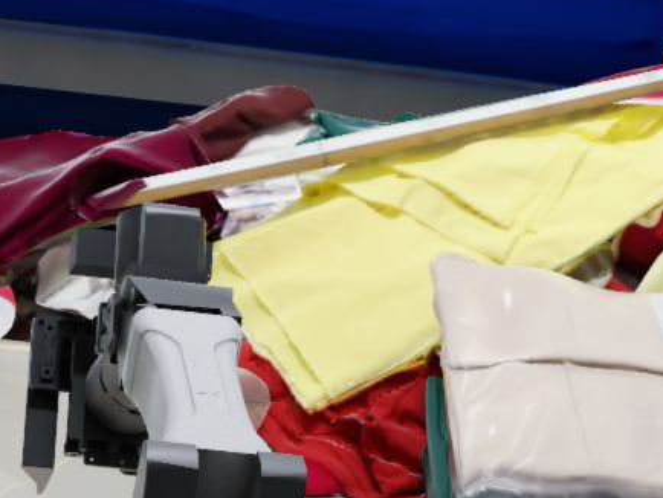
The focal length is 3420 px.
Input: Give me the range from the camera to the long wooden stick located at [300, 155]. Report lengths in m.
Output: ~2.91m
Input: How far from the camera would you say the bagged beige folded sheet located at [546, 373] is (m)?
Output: ~2.64m
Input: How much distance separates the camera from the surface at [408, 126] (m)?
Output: ~2.91m
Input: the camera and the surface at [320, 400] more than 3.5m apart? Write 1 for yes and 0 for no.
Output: 0
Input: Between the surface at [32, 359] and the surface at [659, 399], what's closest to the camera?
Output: the surface at [32, 359]
